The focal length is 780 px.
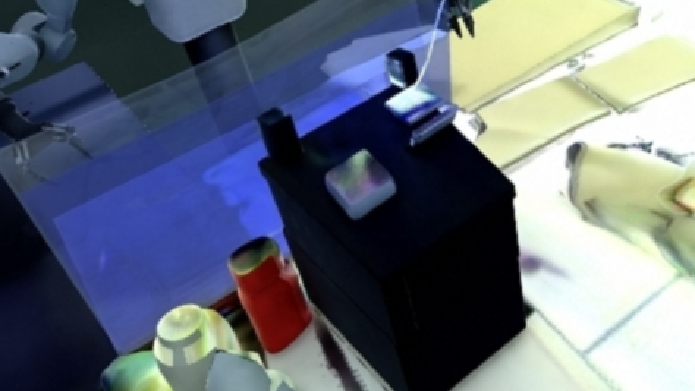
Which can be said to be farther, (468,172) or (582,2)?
(582,2)

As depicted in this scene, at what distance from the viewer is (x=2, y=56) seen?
1.758 meters

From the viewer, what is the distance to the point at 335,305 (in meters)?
1.379

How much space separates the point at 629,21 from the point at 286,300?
1.236 meters

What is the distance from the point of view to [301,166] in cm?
129.0

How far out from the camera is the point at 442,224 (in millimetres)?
1115

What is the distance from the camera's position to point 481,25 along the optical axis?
215.2 centimetres

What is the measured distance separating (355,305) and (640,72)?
1.027m

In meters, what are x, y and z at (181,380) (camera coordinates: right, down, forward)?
(-0.272, 0.308, 1.384)

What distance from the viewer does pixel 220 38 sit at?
1973 millimetres

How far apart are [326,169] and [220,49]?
833mm

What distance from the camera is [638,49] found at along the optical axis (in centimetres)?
191.3

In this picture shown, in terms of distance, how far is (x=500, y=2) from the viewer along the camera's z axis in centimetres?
222.9

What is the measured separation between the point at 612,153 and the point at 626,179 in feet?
0.290

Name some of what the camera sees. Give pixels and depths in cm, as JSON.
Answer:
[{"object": "black box", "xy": [421, 296], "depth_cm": 115.1}]

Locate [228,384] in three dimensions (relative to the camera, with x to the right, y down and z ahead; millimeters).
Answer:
(-177, 288, 1253)

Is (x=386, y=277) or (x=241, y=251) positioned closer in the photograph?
(x=386, y=277)
